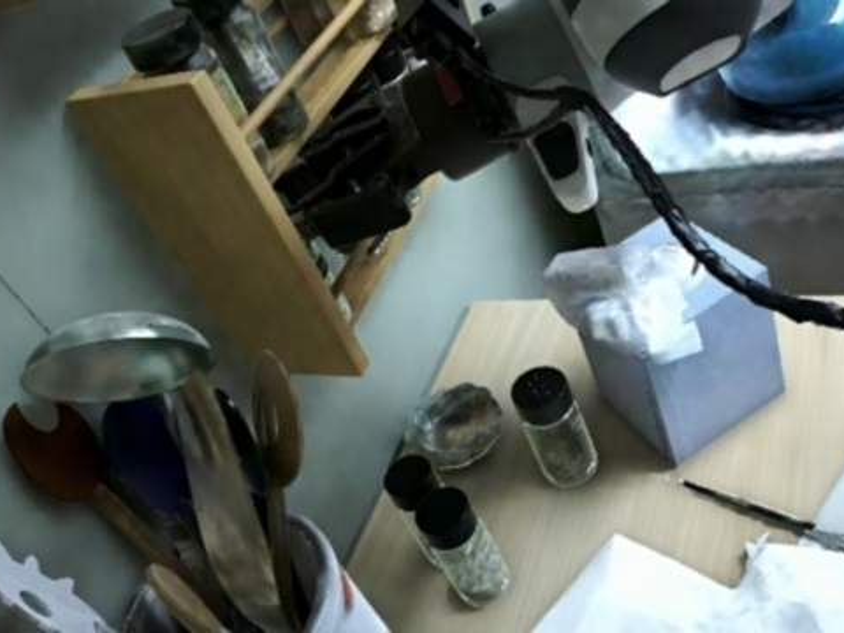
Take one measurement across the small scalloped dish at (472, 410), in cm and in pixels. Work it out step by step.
Physical span ≈ 8.6 cm
Edge pixels: (411, 450), (497, 402)
Apparent span = sqrt((497 - 411)^2 + (450 - 402)^2) = 98 px
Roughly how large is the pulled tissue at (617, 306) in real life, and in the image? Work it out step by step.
Physical span ≈ 9.2 cm
Edge pixels: (561, 315), (683, 297)
Apparent span = sqrt((683 - 561)^2 + (315 - 297)^2) = 123 px
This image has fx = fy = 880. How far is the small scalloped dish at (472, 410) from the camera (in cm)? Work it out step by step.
Distance = focal length * physical span / apparent span = 880 * 8.6 / 98 = 77.2 cm
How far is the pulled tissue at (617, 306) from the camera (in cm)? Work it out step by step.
Distance = focal length * physical span / apparent span = 880 * 9.2 / 123 = 65.8 cm
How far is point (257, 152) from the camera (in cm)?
53.0
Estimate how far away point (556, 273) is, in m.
0.69
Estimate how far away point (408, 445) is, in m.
0.78
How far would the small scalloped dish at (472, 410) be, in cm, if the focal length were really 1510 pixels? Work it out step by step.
Distance = focal length * physical span / apparent span = 1510 * 8.6 / 98 = 132.5 cm
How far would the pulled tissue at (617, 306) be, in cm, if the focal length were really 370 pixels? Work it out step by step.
Distance = focal length * physical span / apparent span = 370 * 9.2 / 123 = 27.7 cm
